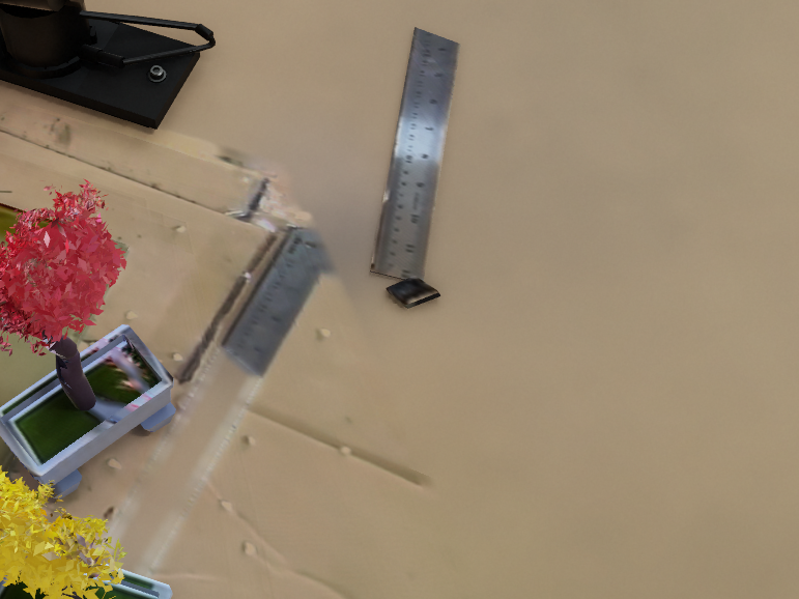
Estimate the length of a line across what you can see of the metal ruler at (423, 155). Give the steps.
Real size ≈ 3.6 cm
Edges: (391, 150), (442, 159)
Apparent size = √((442 - 391)² + (159 - 150)²) = 52 px
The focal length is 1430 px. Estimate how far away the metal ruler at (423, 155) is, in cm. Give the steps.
Depth = focal length · real size / apparent size = 1430 · 3.6 / 52 = 99.0 cm
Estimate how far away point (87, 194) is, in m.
0.745
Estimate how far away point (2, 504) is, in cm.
67.9
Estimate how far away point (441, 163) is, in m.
1.004
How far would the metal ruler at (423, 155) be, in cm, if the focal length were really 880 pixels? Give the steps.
Depth = focal length · real size / apparent size = 880 · 3.6 / 52 = 60.9 cm
